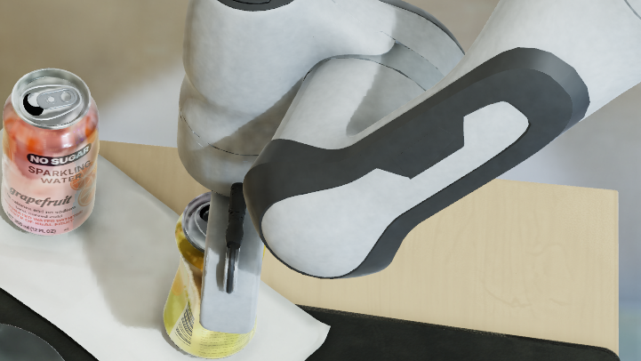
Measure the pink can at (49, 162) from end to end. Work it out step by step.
Actual span ~ 12.3 cm
Edges: (48, 236), (52, 68)
Apparent span = sqrt((52 - 48)**2 + (236 - 68)**2) = 168 px
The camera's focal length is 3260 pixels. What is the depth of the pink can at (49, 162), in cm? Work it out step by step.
Distance from the camera = focal length * actual span / apparent span = 3260 * 12.3 / 168 = 238.7 cm
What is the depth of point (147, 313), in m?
2.261
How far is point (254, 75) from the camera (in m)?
1.969
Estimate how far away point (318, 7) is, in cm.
194.4
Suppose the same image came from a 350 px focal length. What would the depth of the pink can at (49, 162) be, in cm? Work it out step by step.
Distance from the camera = focal length * actual span / apparent span = 350 * 12.3 / 168 = 25.6 cm
